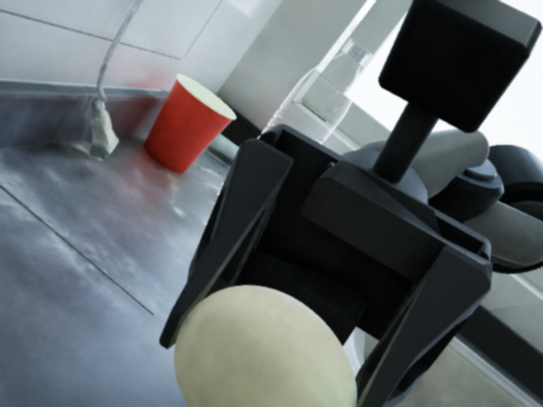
the depth at the red paper cup at (169, 147)?
Approx. 59.4 cm
the depth at point (461, 396)?
Approx. 75.7 cm
the depth at point (262, 342)?
Approx. 14.8 cm
